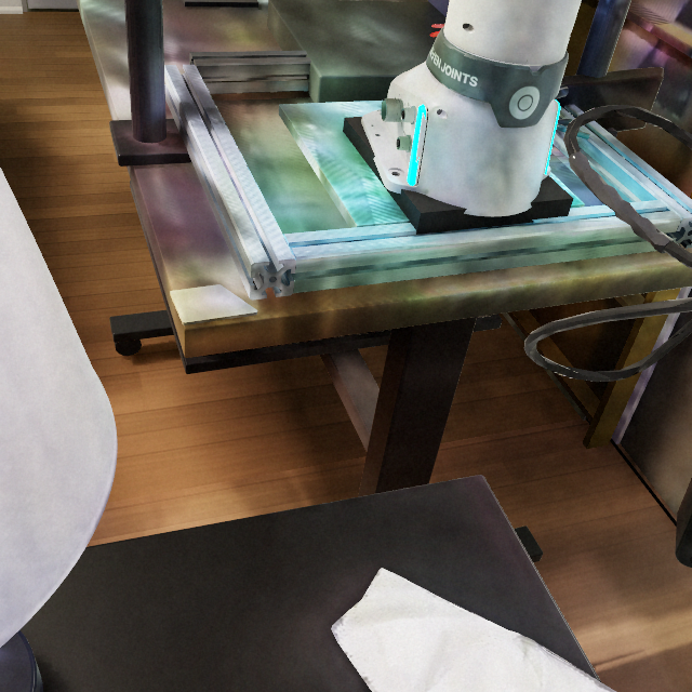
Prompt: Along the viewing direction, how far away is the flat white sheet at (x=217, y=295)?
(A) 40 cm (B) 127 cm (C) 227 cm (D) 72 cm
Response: D

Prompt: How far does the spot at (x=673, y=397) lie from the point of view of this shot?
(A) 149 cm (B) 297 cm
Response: A

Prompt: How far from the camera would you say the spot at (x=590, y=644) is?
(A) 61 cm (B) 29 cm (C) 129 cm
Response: C

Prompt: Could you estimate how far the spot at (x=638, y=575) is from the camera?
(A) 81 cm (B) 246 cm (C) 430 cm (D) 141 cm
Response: D

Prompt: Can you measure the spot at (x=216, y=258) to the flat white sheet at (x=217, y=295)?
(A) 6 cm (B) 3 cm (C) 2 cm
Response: A

